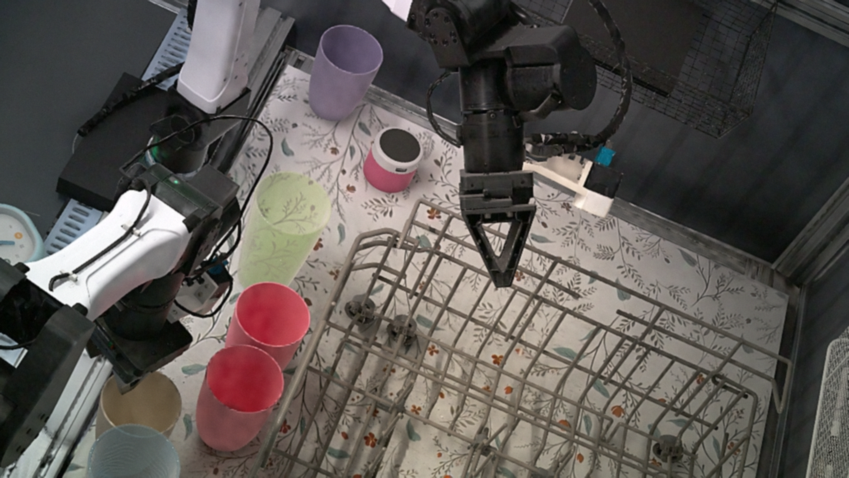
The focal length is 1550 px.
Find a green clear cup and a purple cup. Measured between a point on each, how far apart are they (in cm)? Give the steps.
Green clear cup: pixel (279, 209), depth ~ 170.8 cm
Purple cup: pixel (332, 73), depth ~ 183.2 cm
Offset in the image plane ~ 17.1 cm
Depth offset = 183.2 - 170.8 = 12.4 cm
Straight-line distance = sqrt(offset in the image plane**2 + depth offset**2) = sqrt(17.1**2 + 12.4**2) = 21.1 cm
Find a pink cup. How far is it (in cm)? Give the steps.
Location: (221, 412)
Edge pixels: (206, 443), (262, 350)
Size in the image = sqrt((262 - 206)**2 + (443 - 350)**2) = 109 px
Real size ~ 11.5 cm
Depth = focal length * real size / size in the image = 1550 * 11.5 / 109 = 163.5 cm
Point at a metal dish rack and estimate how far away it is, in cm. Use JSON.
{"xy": [403, 323], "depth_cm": 171.8}
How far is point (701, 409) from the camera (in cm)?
168.7
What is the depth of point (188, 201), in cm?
127.8
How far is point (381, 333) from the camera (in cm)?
175.3
